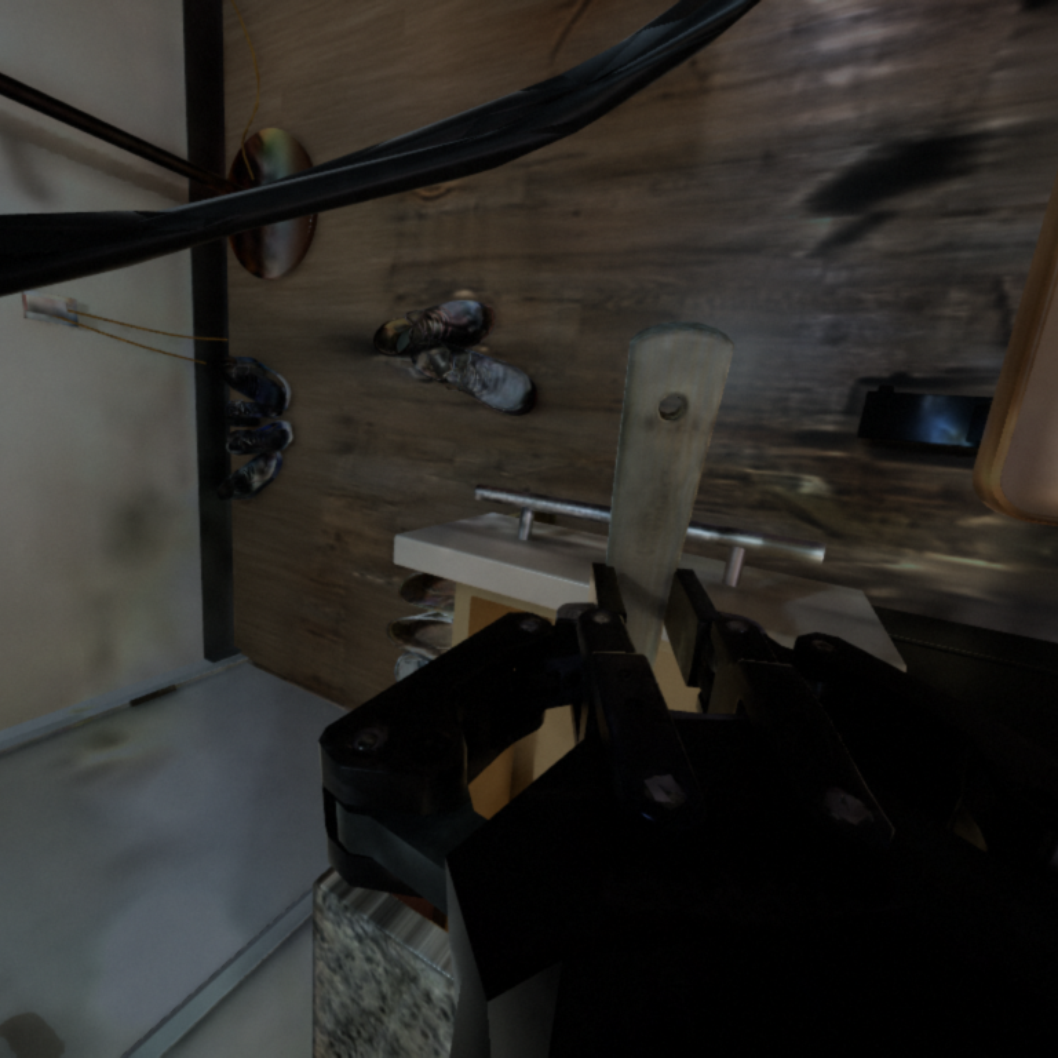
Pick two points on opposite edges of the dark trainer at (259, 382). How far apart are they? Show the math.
Actual span: about 24.0 cm
Endpoints: (221, 361), (290, 400)
Span in the image = sqrt((290 - 221)^2 + (400 - 361)^2) = 79 px
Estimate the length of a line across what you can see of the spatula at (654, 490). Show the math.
Actual span: about 2.5 cm
Endpoints: (614, 481), (694, 500)
Span in the image = sqrt((694 - 614)^2 + (500 - 481)^2) = 82 px
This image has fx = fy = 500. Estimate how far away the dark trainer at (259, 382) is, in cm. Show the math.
Depth = focal length * actual span / span in the image = 500 * 24.0 / 79 = 151.9 cm
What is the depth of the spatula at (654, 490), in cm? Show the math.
Depth = focal length * actual span / span in the image = 500 * 2.5 / 82 = 15.2 cm
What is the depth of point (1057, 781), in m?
0.082
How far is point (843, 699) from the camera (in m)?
0.121
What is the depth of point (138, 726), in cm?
139.2
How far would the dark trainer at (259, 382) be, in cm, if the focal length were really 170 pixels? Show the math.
Depth = focal length * actual span / span in the image = 170 * 24.0 / 79 = 51.6 cm
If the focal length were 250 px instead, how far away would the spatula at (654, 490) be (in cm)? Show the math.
Depth = focal length * actual span / span in the image = 250 * 2.5 / 82 = 7.6 cm
